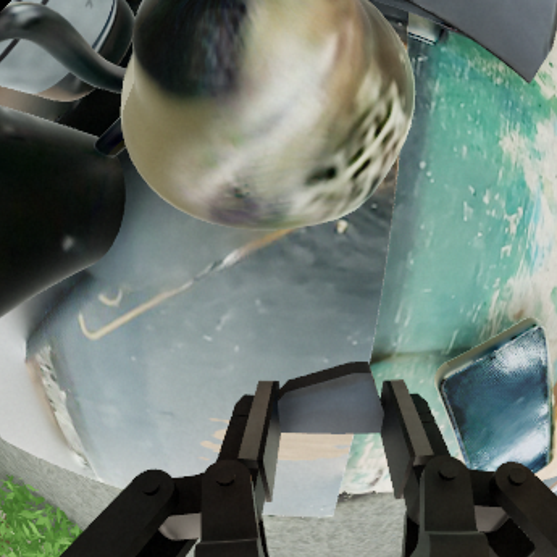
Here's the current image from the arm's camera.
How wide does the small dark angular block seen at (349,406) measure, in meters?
0.034 meters, roughly.
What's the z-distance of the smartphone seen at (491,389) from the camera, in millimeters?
About 150 millimeters.
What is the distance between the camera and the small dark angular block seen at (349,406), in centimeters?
Its depth is about 9.8 centimeters.
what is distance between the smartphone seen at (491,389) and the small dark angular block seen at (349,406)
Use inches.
It's about 4.2 inches.
